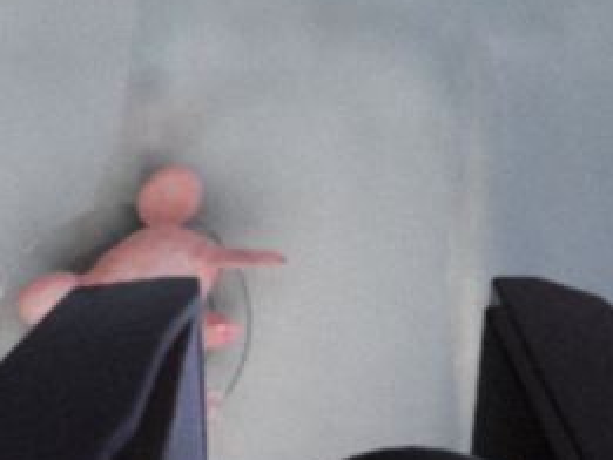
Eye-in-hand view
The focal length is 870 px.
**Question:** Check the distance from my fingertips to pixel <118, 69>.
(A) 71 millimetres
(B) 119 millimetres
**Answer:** B

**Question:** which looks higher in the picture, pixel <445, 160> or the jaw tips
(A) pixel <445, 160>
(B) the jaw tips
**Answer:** A

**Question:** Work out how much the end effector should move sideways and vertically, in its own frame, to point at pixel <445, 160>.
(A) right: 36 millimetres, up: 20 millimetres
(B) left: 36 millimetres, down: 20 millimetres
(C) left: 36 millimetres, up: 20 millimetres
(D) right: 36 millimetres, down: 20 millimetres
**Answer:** D

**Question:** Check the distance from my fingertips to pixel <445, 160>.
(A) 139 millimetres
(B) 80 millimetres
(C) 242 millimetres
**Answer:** A

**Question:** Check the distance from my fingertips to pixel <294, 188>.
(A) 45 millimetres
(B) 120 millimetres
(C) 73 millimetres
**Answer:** B

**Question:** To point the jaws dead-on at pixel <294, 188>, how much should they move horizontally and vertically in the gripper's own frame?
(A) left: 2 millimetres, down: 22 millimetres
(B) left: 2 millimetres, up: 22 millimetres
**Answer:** A

